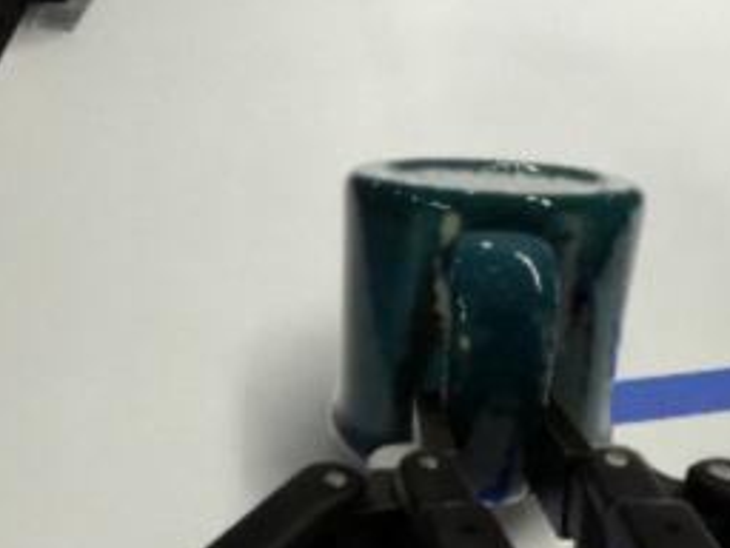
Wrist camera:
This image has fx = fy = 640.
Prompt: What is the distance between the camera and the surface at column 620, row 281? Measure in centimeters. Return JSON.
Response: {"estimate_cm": 18.8}

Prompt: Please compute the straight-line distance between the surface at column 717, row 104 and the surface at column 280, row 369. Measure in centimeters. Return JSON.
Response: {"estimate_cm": 41.6}

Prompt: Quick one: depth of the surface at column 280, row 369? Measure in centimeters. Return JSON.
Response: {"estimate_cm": 28.4}

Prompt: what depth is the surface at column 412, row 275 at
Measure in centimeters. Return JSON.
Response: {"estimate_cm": 18.3}

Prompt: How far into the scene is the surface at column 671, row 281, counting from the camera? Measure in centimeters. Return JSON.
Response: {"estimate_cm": 33.7}

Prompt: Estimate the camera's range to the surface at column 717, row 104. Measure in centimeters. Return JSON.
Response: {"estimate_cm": 50.4}

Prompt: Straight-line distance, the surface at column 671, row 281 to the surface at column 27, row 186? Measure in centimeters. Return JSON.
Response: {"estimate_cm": 37.2}

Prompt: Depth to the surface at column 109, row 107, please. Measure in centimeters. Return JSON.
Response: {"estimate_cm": 47.7}

